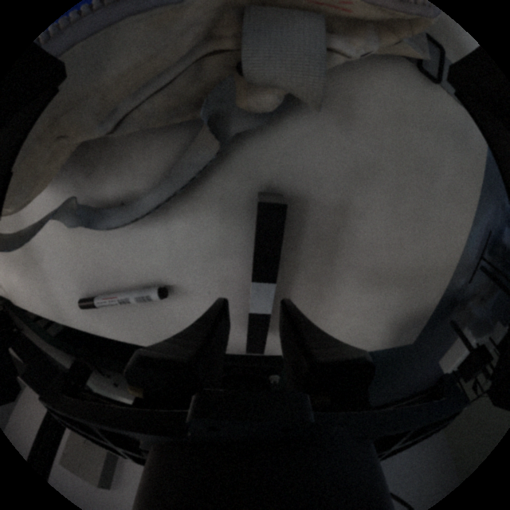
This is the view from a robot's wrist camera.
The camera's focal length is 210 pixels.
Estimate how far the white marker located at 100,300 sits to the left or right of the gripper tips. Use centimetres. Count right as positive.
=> -17.0
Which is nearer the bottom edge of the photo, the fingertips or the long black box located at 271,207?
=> the fingertips
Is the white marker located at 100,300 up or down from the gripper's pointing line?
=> down
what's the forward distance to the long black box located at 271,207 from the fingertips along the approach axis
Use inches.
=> 0.7
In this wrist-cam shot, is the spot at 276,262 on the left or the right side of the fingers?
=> right
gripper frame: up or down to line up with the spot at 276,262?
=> up
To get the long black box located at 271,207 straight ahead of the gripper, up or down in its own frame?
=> up
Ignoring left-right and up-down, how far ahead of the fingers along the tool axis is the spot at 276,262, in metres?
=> 0.024
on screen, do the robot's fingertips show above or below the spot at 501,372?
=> above
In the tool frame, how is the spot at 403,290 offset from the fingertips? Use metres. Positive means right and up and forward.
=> (0.159, -0.024, 0.060)
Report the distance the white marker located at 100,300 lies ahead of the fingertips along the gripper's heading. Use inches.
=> 2.2
